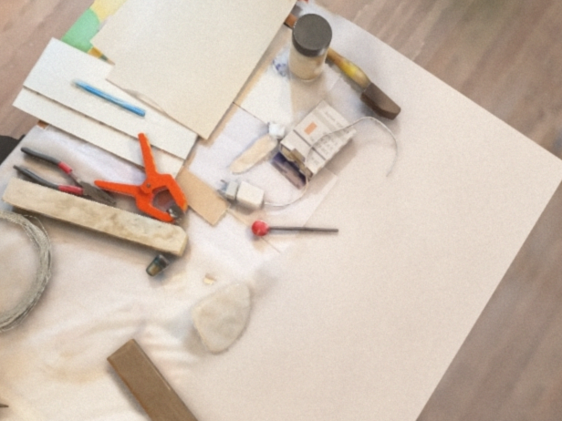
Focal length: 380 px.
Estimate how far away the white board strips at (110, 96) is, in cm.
67.8
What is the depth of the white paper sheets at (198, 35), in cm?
70.6
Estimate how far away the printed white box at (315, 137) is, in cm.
65.8
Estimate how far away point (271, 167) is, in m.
0.664
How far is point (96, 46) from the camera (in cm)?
67.2
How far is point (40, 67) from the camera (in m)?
0.661
